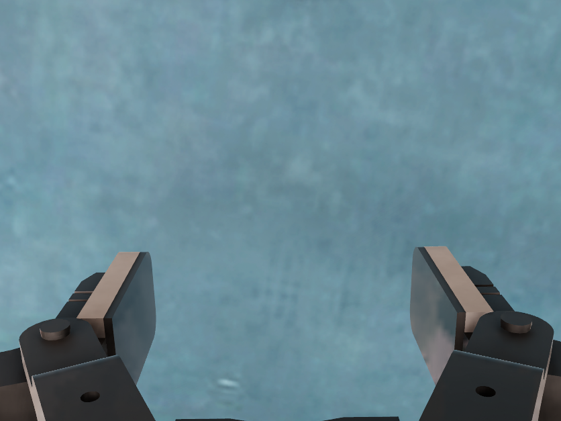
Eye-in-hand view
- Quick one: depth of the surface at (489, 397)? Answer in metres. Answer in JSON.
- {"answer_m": 0.083}
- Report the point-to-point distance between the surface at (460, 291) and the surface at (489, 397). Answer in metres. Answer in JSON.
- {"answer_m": 0.046}
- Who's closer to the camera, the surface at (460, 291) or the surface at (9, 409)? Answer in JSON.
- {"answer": "surface at (9, 409)"}
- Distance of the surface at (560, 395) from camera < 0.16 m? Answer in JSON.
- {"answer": true}
